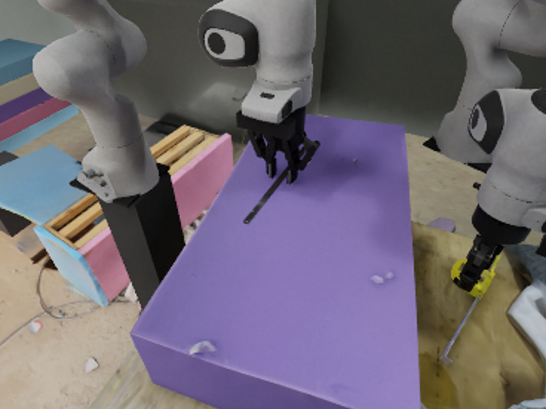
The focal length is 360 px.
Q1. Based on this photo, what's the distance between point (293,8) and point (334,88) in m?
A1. The distance from point (293,8) to point (334,88) is 2.069 m.

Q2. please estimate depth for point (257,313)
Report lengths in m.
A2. Point (257,313) appears at a camera distance of 0.486 m.

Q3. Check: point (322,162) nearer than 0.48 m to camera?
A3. no

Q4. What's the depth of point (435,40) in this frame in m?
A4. From the look of it, point (435,40) is 1.973 m from the camera.

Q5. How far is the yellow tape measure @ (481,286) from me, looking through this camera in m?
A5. The image puts the yellow tape measure @ (481,286) at a depth of 0.673 m.

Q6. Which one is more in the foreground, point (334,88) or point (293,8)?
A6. Of point (293,8) and point (334,88), the one nearer the lens is point (293,8).

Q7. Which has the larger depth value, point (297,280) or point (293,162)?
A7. Out of point (297,280) and point (293,162), the one further from the camera is point (293,162).

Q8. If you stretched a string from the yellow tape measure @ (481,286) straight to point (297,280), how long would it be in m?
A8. A straight line from the yellow tape measure @ (481,286) to point (297,280) would be 0.355 m long.

